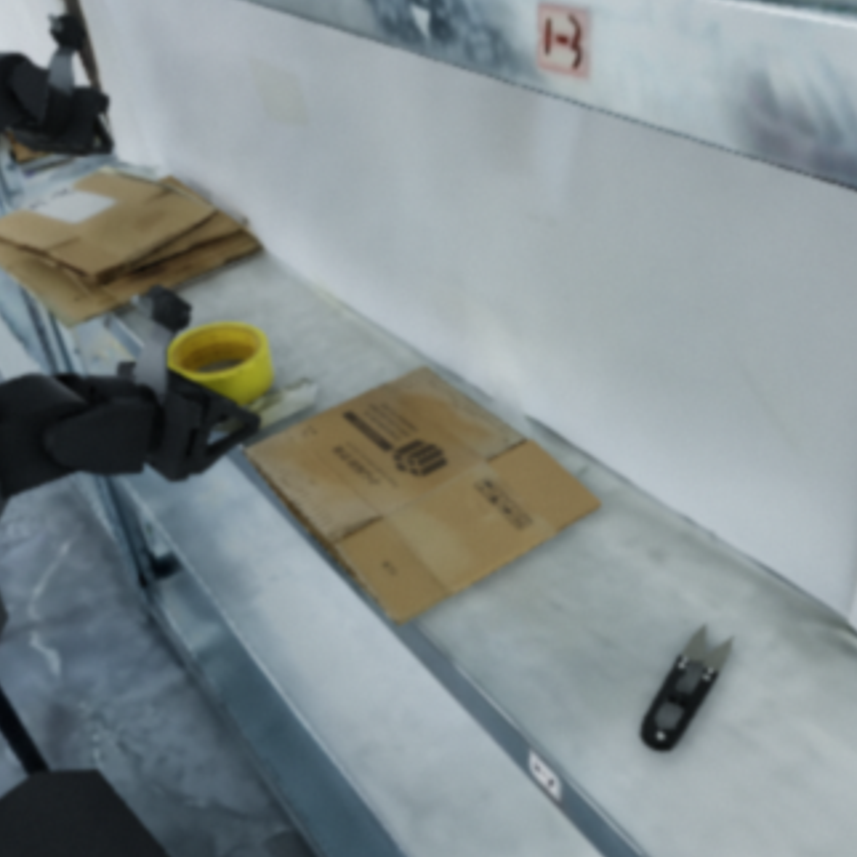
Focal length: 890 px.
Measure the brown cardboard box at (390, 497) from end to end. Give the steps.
True size ≈ 18.5 cm
Edge pixels: (316, 542), (510, 426)
Size in the image = sqrt((510 - 316)^2 + (542 - 426)^2) = 226 px
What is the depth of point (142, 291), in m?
0.980
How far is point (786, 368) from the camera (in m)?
0.486
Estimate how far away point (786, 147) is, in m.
0.233
